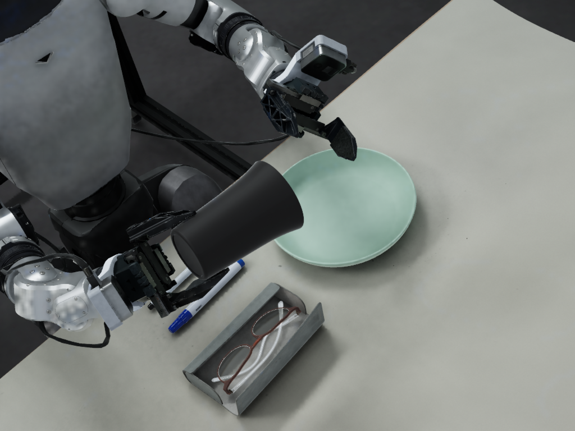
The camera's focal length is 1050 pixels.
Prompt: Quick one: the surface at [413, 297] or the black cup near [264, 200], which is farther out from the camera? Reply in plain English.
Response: Farther: the surface at [413, 297]

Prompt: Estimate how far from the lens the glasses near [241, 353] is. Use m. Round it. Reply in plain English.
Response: Roughly 1.2 metres from the viewpoint.

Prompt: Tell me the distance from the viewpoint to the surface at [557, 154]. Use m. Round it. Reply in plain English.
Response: The depth is 1.4 metres.

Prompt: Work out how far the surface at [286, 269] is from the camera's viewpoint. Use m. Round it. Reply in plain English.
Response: Around 1.3 metres.

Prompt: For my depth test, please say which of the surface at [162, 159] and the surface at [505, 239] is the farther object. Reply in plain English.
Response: the surface at [162, 159]

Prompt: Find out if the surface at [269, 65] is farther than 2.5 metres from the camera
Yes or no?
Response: no

